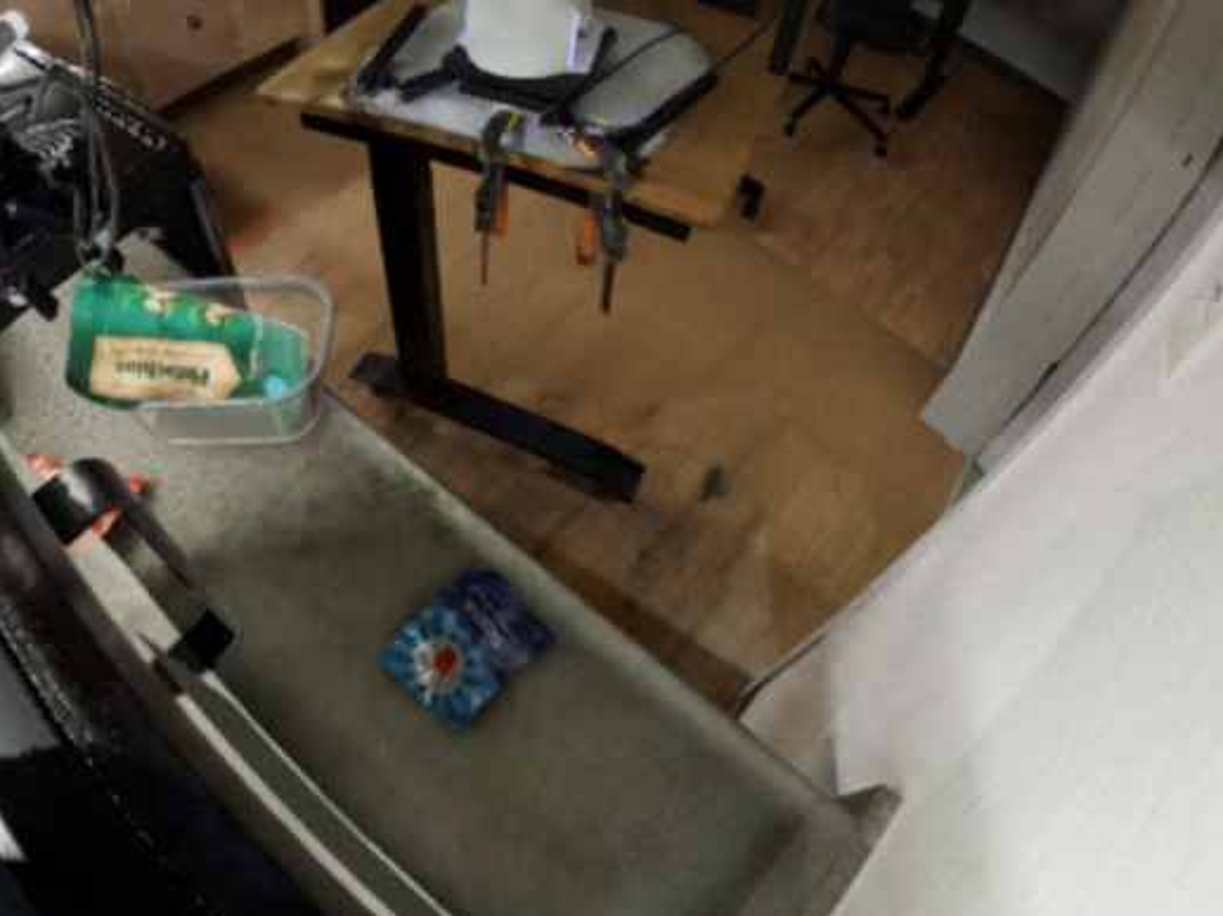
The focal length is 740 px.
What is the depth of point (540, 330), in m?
1.777
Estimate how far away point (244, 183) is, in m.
2.041
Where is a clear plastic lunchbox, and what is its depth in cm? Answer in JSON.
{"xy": [296, 301], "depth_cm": 58.2}
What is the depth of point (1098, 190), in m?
0.995
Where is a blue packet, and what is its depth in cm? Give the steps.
Pixel: (471, 618)
Endpoints: (415, 693), (515, 598)
Size in pixels = sqrt((515 - 415)^2 + (693 - 598)^2) = 138 px
True size ≈ 9.6 cm
Distance = focal length * true size / size in pixels = 740 * 9.6 / 138 = 51.5 cm
